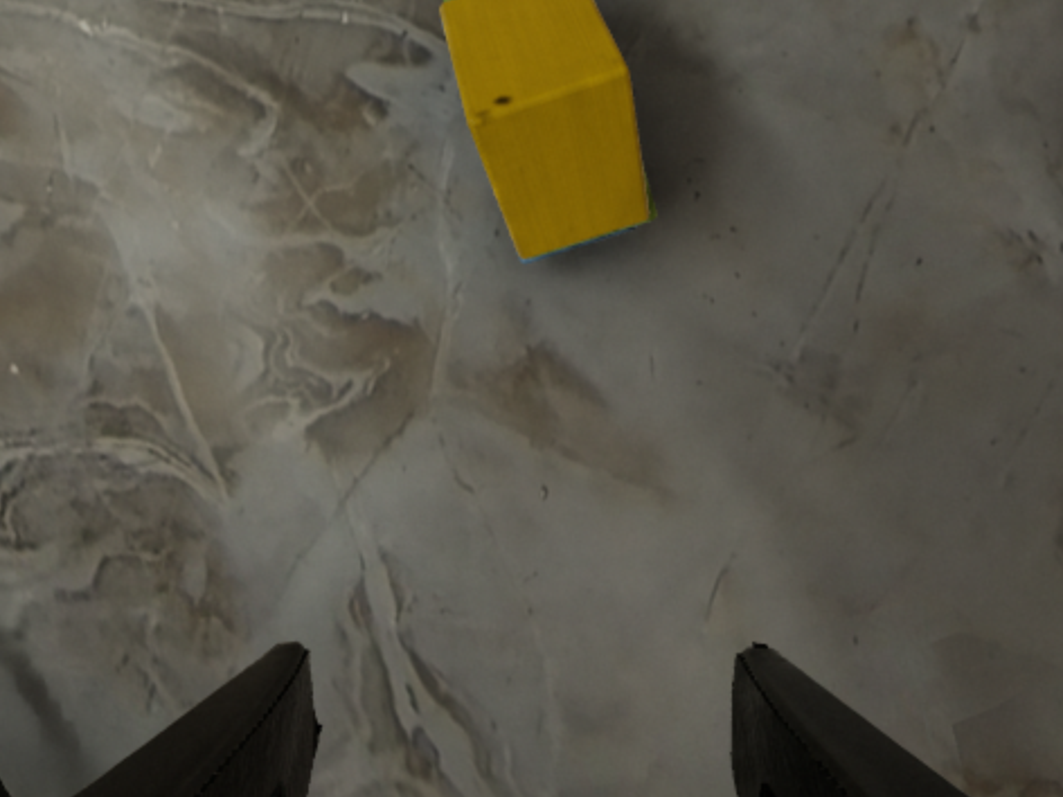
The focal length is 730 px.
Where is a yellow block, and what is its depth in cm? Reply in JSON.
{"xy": [546, 82], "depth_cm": 12.3}
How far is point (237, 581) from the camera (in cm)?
20.0
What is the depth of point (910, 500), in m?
0.191
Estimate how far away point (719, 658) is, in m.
0.199
